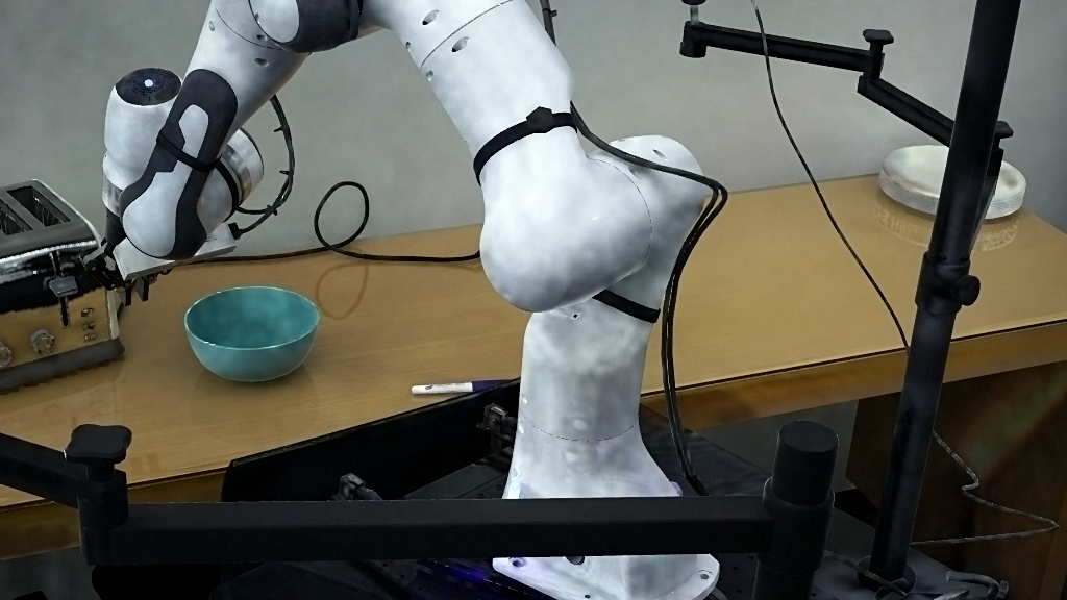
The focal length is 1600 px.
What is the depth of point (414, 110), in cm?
241.1
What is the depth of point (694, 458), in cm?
176.3
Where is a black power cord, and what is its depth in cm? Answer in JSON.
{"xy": [406, 258], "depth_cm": 237.7}
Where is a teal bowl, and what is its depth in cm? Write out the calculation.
Pixel: (253, 351)
Endpoints: (186, 333), (316, 333)
Size in the image = 316 - 186 = 130 px
True size ≈ 16.2 cm
Distance = focal length · true size / size in the image = 1600 · 16.2 / 130 = 199.4 cm
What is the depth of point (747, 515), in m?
0.947
